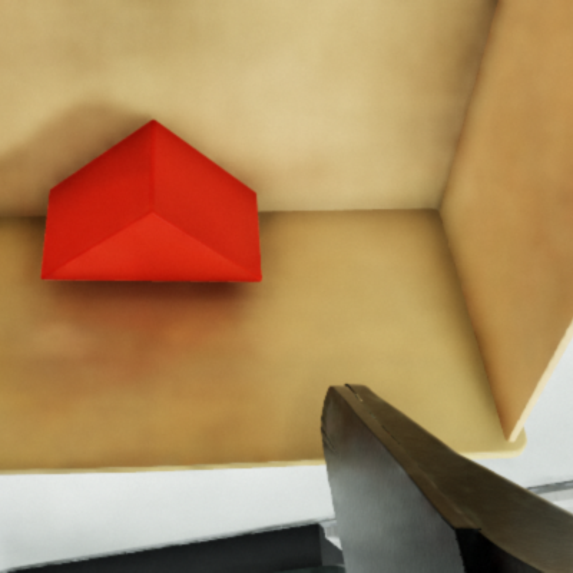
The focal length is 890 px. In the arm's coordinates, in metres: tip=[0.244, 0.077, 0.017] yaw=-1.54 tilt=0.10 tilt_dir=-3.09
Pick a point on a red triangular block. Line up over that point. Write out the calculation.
Red triangular block: at (155, 178)
Where the gripper would land: (143, 83)
Error right in the image ≈ 0.003 m
Error up in the image ≈ -0.009 m
Image right, in the arm's axes = (cos(yaw), sin(yaw)) = (cos(-1.54), sin(-1.54)) = (0.031, -1.000)
Image up, in the arm's axes = (-sin(yaw), cos(yaw)) = (1.000, 0.031)
Move = error right · image right + error up · image up = 0.003 · (0.031, -1.000) + (-0.009) · (1.000, 0.031) = (-0.009, -0.003) m
Target = tip + move = (0.244, 0.077) + (-0.009, -0.003) = (0.235, 0.074) m
Distance to move = √((-0.009)² + (-0.003)²) = 0.009 m
Lined up before the move (within 0.02 m)? 0.009 < 0.02, so yes
